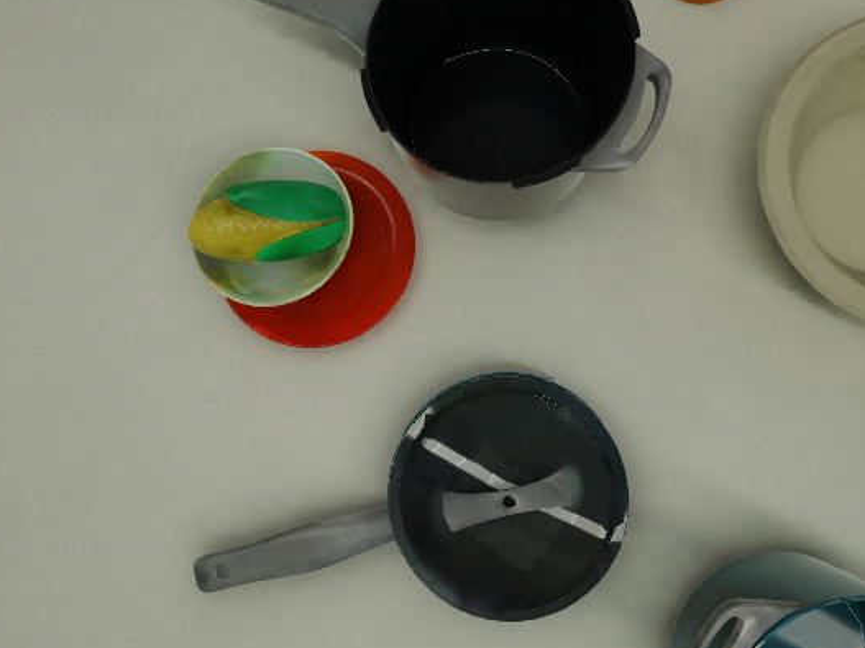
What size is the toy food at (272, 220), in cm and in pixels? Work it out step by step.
Physical size: about 7.3 cm
Opposite edges: (190, 220), (346, 220)
Apparent size = 346 - 190 = 156 px
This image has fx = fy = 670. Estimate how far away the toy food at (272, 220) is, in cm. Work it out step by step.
Depth = focal length * physical size / apparent size = 670 * 7.3 / 156 = 31.4 cm
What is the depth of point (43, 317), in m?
0.361
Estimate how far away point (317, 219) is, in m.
0.314
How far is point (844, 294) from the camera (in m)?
0.308
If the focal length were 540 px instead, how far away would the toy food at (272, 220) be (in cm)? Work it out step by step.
Depth = focal length * physical size / apparent size = 540 * 7.3 / 156 = 25.3 cm
